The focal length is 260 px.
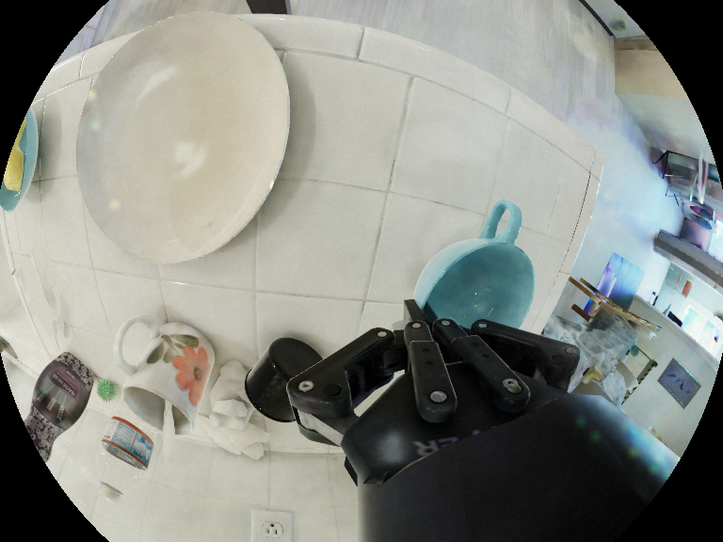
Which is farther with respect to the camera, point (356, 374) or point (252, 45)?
point (252, 45)

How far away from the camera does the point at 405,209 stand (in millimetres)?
227

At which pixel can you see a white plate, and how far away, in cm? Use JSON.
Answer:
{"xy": [218, 141], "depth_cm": 16.5}

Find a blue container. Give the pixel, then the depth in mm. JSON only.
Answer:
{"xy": [452, 284], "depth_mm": 210}

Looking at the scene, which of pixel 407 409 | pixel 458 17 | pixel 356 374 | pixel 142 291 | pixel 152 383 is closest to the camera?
pixel 407 409

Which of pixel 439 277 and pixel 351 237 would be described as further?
pixel 351 237

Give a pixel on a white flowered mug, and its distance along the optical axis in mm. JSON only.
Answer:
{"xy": [176, 358], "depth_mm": 194}

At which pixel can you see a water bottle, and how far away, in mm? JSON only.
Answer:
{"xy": [126, 428], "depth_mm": 161}

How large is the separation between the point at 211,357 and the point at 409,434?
268mm

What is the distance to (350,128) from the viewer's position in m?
0.19

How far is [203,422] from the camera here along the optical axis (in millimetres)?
308

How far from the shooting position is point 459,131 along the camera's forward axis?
20.2cm

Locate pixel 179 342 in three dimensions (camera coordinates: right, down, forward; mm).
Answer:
(-189, 74, 211)

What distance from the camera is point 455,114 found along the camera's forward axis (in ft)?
0.64

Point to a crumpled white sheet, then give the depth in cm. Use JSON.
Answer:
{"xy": [231, 426], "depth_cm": 28.3}

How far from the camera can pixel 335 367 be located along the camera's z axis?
93 millimetres

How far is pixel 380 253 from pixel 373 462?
0.661ft

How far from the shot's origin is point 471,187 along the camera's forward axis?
0.23 m

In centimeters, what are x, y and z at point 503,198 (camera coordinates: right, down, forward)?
(15.3, -7.9, 23.8)

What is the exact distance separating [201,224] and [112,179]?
114 mm

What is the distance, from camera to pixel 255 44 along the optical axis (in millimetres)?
123

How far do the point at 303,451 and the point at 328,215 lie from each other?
0.43 meters
